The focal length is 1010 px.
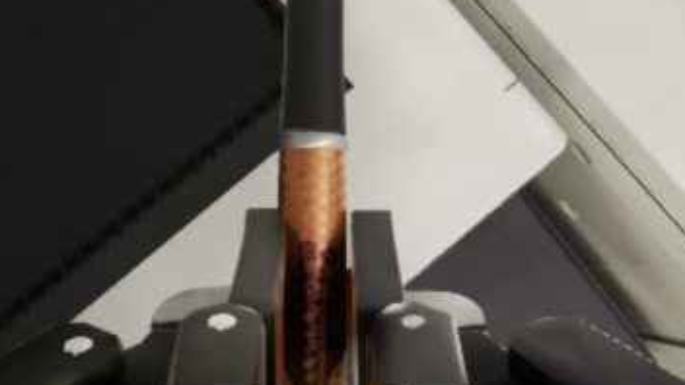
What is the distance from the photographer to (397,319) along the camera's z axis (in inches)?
5.55

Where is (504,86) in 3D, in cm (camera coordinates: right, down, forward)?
(4.7, -3.0, 29.0)

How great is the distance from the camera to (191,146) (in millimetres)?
287

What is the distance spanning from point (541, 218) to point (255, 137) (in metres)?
0.20

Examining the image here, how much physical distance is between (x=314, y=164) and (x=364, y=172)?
114 mm

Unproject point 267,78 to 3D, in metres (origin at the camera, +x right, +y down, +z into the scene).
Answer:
(-0.021, -0.033, 0.289)

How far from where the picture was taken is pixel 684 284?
1.244 feet

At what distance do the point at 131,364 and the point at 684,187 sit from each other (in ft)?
0.69

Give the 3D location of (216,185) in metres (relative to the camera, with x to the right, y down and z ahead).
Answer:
(-0.036, -0.002, 0.286)

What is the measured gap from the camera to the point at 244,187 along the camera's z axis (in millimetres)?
287

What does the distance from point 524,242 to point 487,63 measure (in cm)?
17.6

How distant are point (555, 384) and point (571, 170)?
0.907 ft

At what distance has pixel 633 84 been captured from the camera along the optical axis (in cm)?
30.5

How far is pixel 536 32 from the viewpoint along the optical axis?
31.1 cm

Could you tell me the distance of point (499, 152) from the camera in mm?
288

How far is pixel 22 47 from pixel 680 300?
26.4 cm

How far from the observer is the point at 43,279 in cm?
28.4

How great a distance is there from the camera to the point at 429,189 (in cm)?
28.8
